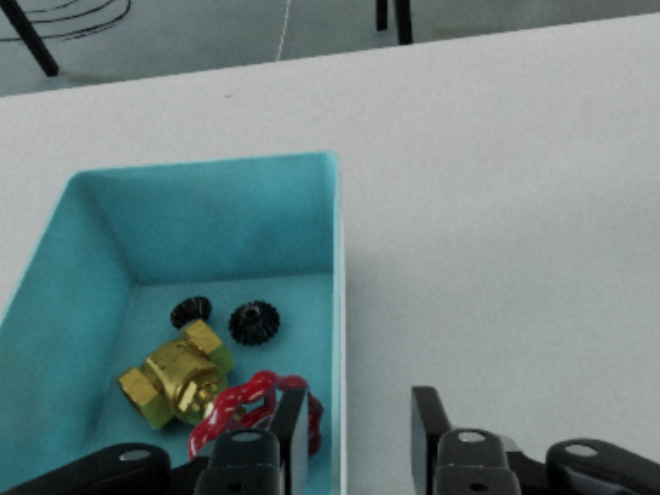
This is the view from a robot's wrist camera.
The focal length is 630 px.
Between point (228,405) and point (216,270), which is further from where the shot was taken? point (216,270)
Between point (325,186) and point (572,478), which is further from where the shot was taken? point (325,186)
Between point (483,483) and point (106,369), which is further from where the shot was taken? point (106,369)
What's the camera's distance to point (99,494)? 101 mm
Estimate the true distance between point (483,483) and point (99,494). 59 mm
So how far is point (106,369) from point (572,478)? 202 mm
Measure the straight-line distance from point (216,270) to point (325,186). 68 mm
